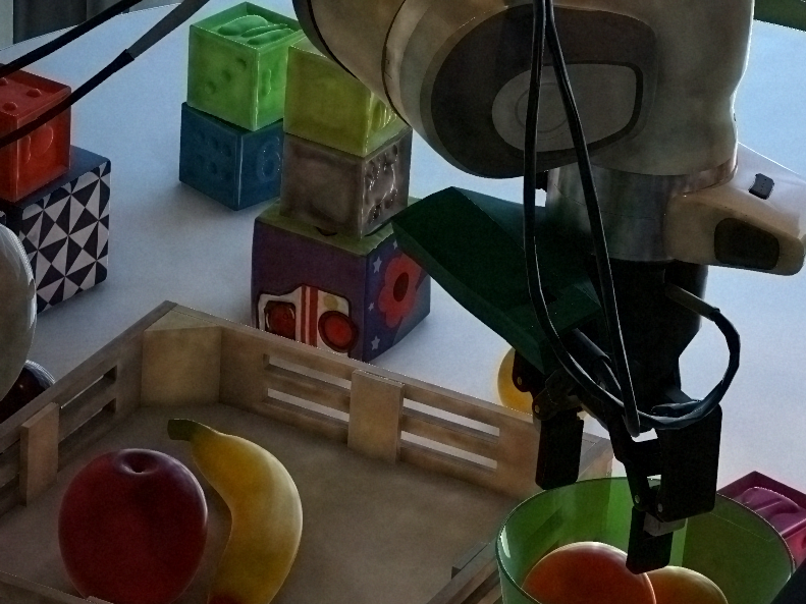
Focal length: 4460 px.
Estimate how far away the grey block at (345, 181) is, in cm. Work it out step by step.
Physical size ~ 7.6 cm
Endpoints: (281, 177), (409, 185)
Size in the image = sqrt((409 - 281)**2 + (185 - 177)**2) = 128 px
Depth = focal length * physical size / size in the image = 4460 * 7.6 / 128 = 264.8 cm
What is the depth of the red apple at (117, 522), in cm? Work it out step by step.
Physical size ~ 7.6 cm
Endpoints: (60, 508), (205, 546)
Size in the image = sqrt((205 - 60)**2 + (546 - 508)**2) = 150 px
Depth = focal length * physical size / size in the image = 4460 * 7.6 / 150 = 226.0 cm
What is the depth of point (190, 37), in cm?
269.0
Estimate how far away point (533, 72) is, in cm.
190.8
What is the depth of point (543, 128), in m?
2.009
